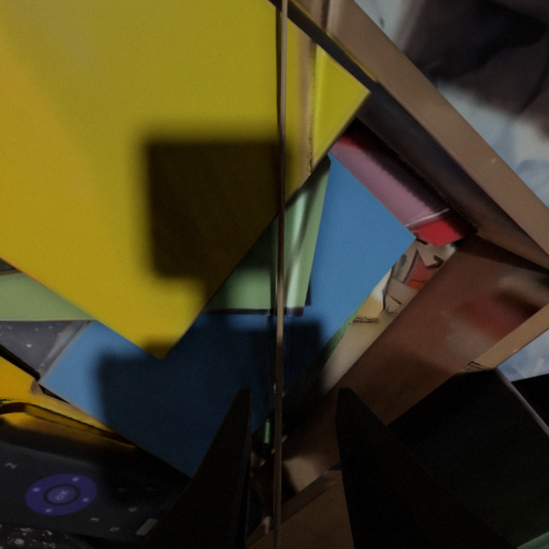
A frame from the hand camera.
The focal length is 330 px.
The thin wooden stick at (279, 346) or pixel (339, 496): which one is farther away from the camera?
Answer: Pixel (339, 496)
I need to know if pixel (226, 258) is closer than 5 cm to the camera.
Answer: No
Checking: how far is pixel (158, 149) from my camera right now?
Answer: Approximately 9.7 cm
